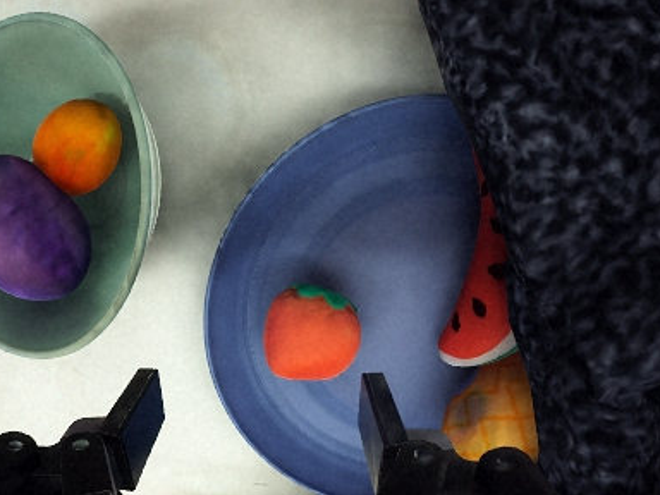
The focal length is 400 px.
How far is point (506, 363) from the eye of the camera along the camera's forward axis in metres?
0.192

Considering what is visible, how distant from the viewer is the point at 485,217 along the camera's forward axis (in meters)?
0.187

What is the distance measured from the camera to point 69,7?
7.92 inches

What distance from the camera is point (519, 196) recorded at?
0.461 feet

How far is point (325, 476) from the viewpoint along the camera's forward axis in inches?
9.13

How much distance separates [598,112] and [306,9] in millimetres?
165

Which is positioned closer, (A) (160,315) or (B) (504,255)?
(B) (504,255)

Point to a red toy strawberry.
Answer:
(320,323)

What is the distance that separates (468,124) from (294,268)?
12.2 centimetres

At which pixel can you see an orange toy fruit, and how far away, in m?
(85,128), 0.162 m

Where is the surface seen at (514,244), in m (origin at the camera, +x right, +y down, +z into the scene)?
(0.074, -0.001, 0.149)

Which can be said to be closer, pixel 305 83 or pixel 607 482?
pixel 607 482

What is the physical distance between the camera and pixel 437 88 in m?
0.212

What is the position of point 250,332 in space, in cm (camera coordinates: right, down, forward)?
(-4.6, 5.0, 22.8)

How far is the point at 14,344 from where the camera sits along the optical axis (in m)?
0.155

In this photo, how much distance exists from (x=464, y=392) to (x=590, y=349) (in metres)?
0.101

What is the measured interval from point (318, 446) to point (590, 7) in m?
0.275

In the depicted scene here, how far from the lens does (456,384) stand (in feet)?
0.782

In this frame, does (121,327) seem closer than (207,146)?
No
